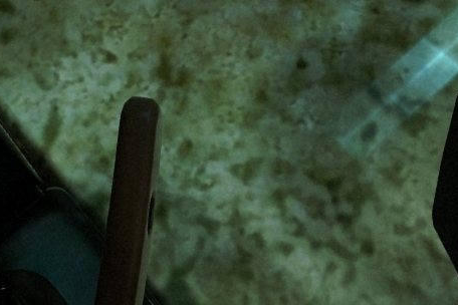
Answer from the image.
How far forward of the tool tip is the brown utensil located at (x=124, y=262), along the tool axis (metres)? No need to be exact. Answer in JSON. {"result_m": 0.05}
